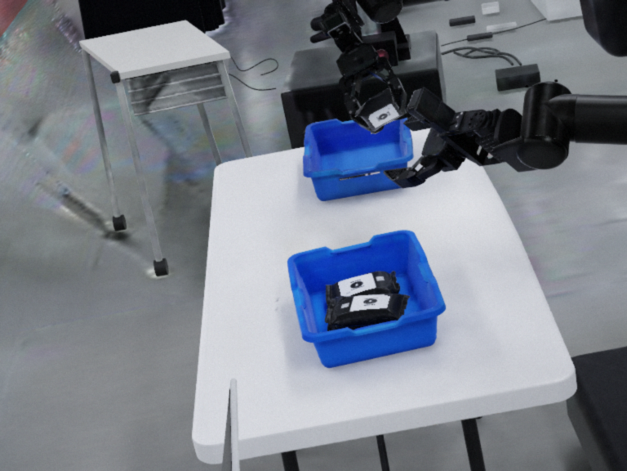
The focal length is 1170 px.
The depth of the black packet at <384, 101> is 2.24m.
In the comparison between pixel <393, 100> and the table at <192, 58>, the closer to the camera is pixel <393, 100>.
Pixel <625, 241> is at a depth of 3.73m.
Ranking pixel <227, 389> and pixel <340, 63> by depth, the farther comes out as pixel <340, 63>.
